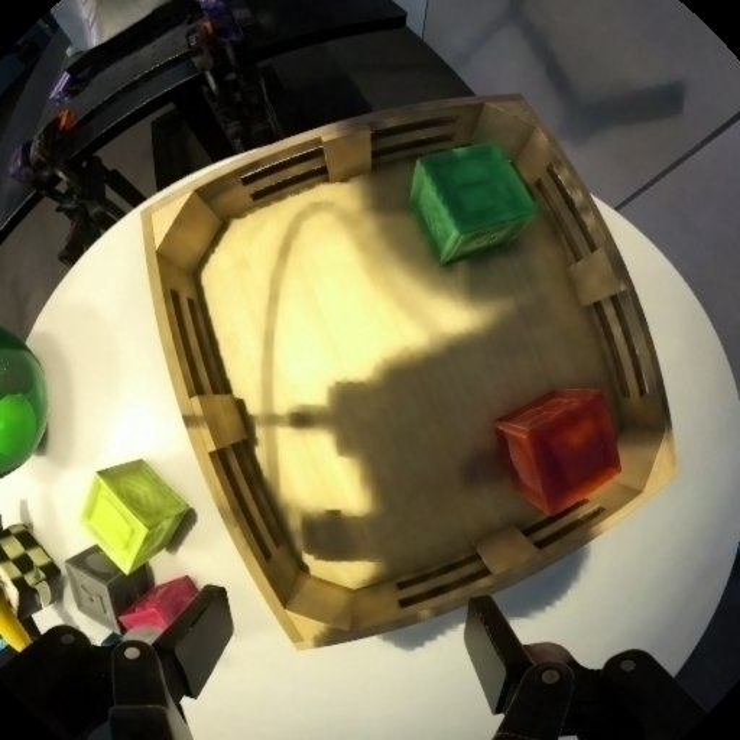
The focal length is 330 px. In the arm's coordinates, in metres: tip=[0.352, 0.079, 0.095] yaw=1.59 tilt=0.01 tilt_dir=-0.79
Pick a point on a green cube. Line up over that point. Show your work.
Green cube: at (483, 204)
Spot straight below the gripper: (358, 504)
Gap right in the image ≈ 0.070 m
Gap up in the image ≈ 0.174 m
Image right, in the arm's axes = (cos(yaw), sin(yaw)) = (cos(1.59), sin(1.59)) = (-0.019, 1.000)
Image up, in the arm's axes = (-sin(yaw), cos(yaw)) = (-1.000, -0.019)
Move = gap right × image right + gap up × image up = 0.070 × (-0.019, 1.000) + 0.174 × (-1.000, -0.019) = (-0.175, 0.067) m
Goal = tip + move = (0.352, 0.079) + (-0.175, 0.067) = (0.177, 0.146) m
Distance to move = √((-0.175)² + 0.067²) = 0.187 m
Lined up already (within 0.02 m)? 0.187 ≥ 0.02, so no
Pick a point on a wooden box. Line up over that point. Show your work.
Wooden box: at (389, 376)
Spot straight below the gripper: (358, 504)
Gap right in the image ≈ 0.021 m
Gap up in the image ≈ 0.083 m
Image right, in the arm's axes = (cos(yaw), sin(yaw)) = (cos(1.59), sin(1.59)) = (-0.019, 1.000)
Image up, in the arm's axes = (-sin(yaw), cos(yaw)) = (-1.000, -0.019)
Move = gap right × image right + gap up × image up = 0.021 × (-0.019, 1.000) + 0.083 × (-1.000, -0.019) = (-0.083, 0.019) m
Goal = tip + move = (0.352, 0.079) + (-0.083, 0.019) = (0.269, 0.098) m
Distance to move = √((-0.083)² + 0.019²) = 0.085 m
Lined up already (within 0.02 m)? 0.085 ≥ 0.02, so no
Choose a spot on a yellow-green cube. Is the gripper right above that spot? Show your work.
Yellow-green cube: at (136, 523)
Spot straight below the gripper: (358, 504)
Gap right in the image ≈ -0.138 m
Gap up in the image ≈ -0.012 m
Image right, in the arm's axes = (cos(yaw), sin(yaw)) = (cos(1.59), sin(1.59)) = (-0.019, 1.000)
Image up, in the arm's axes = (-sin(yaw), cos(yaw)) = (-1.000, -0.019)
Move = gap right × image right + gap up × image up = -0.138 × (-0.019, 1.000) + (-0.012) × (-1.000, -0.019) = (0.015, -0.138) m
Goal = tip + move = (0.352, 0.079) + (0.015, -0.138) = (0.367, -0.059) m
Distance to move = √(0.015² + (-0.138)²) = 0.139 m
Lined up (within 0.02 m)? 0.139 ≥ 0.02, so no
